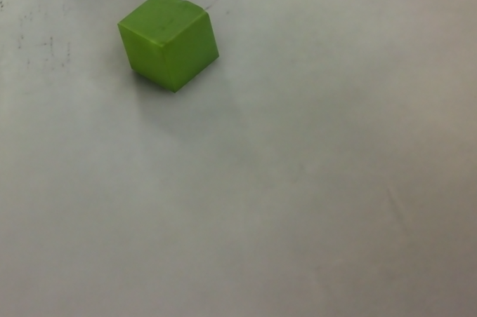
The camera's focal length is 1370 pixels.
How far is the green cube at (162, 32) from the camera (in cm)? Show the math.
Actual size ≈ 4.7 cm
Opposite edges: (140, 5), (197, 74)
Apparent size = sqrt((197 - 140)^2 + (74 - 5)^2) = 89 px
Distance = focal length * actual size / apparent size = 1370 * 4.7 / 89 = 72.3 cm
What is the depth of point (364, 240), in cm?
61.6
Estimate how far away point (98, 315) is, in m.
0.618
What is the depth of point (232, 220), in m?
0.642
